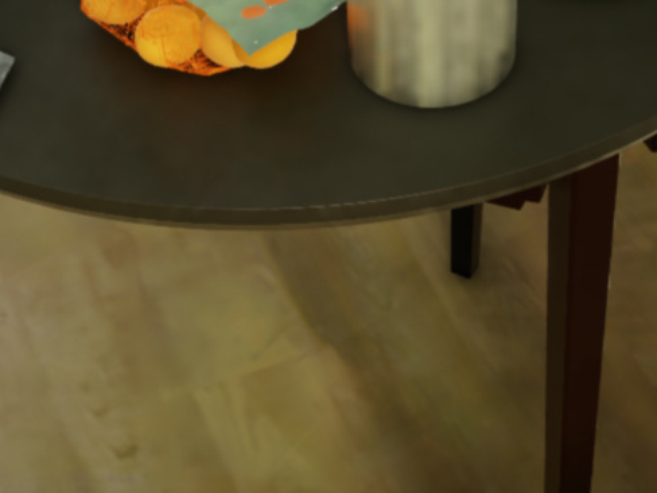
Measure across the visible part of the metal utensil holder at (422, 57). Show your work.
Physical span ~ 12.9 cm
Edges: (347, 11), (516, 3)
Span in the image = sqrt((516 - 347)**2 + (11 - 3)**2) = 169 px
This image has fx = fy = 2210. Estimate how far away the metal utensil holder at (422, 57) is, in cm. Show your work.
Depth = focal length * physical span / span in the image = 2210 * 12.9 / 169 = 168.7 cm
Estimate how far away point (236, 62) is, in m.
1.73
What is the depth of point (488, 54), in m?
1.68
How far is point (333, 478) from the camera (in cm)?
234.8
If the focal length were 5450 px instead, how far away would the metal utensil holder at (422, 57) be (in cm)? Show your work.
Depth = focal length * physical span / span in the image = 5450 * 12.9 / 169 = 416.0 cm
